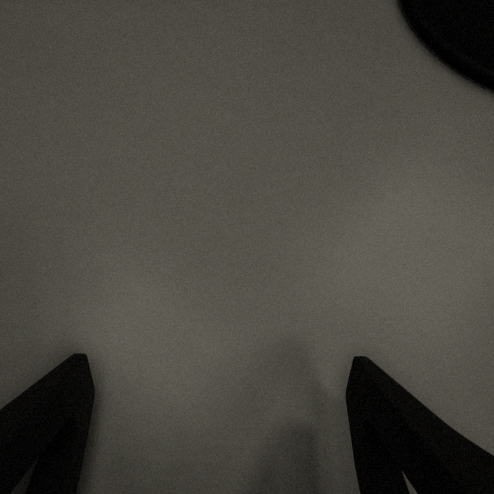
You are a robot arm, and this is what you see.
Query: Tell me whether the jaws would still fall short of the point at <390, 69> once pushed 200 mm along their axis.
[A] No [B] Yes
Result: A
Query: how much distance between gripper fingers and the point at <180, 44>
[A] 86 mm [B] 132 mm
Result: B
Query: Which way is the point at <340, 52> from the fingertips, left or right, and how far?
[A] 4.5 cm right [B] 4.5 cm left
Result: A
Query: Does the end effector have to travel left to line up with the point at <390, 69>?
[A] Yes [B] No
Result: B
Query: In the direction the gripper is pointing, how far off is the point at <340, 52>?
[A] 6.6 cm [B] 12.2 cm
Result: B
